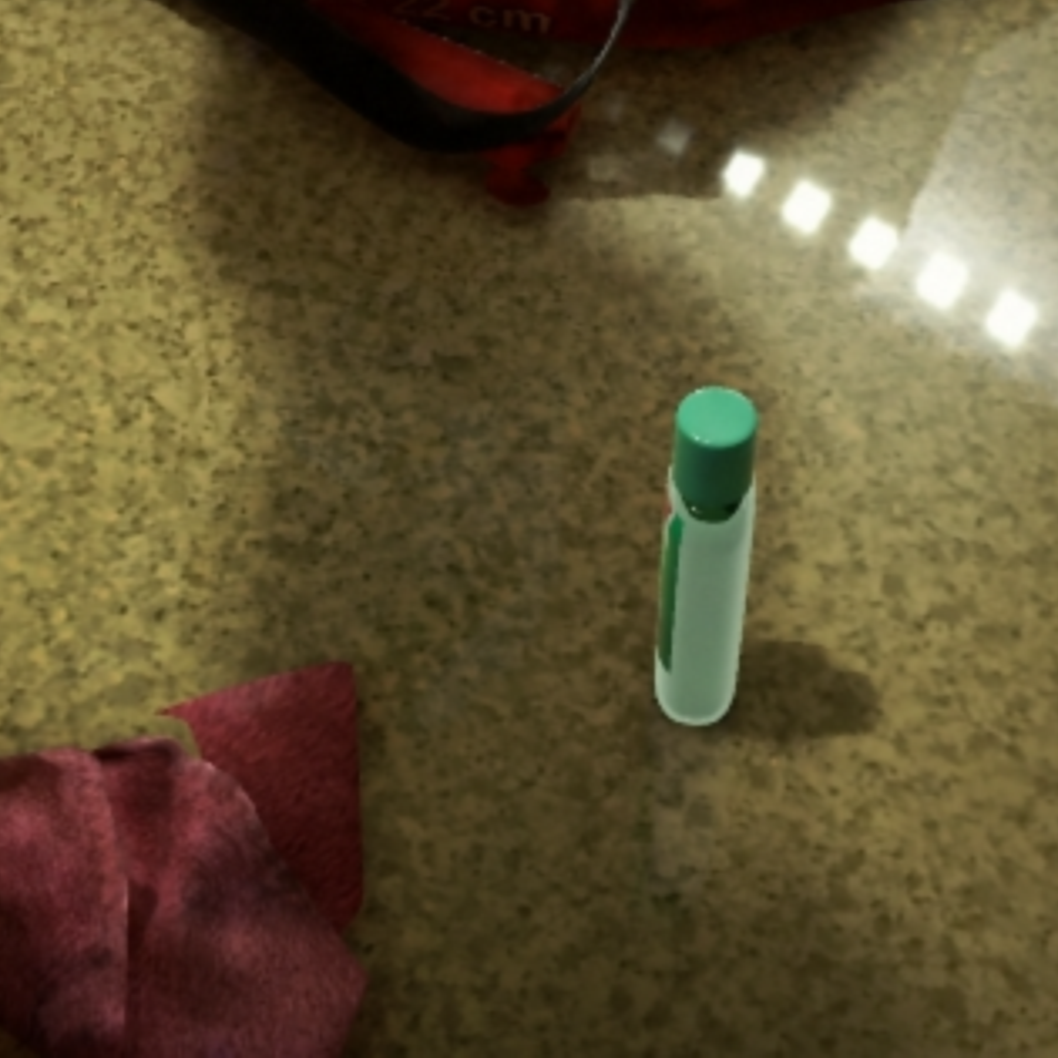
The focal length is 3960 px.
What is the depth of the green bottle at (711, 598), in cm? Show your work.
Real size ≈ 2.4 cm
Edges: (659, 594), (745, 601)
Apparent size = √((745 − 659)² + (601 − 594)²) = 86 px
Distance = focal length × real size ÷ apparent size = 3960 × 2.4 ÷ 86 = 110.5 cm
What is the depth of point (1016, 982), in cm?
108.9
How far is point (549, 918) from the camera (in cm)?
110.3
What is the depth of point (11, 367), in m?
1.241
